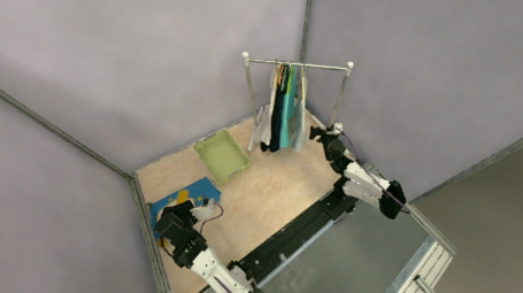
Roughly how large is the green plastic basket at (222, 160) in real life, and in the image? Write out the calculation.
Physical size ≈ 22.6 cm
Opposite edges: (205, 167), (238, 145)
Size in the image = √((238 − 205)² + (167 − 145)²) = 40 px
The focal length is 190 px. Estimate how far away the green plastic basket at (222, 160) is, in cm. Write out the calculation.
Depth = focal length × physical size / size in the image = 190 × 22.6 / 40 = 107.3 cm
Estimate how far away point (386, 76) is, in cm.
88.7
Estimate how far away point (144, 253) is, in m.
0.904
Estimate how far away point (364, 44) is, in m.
0.905
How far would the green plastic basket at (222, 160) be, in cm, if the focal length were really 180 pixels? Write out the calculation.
Depth = focal length × physical size / size in the image = 180 × 22.6 / 40 = 101.7 cm
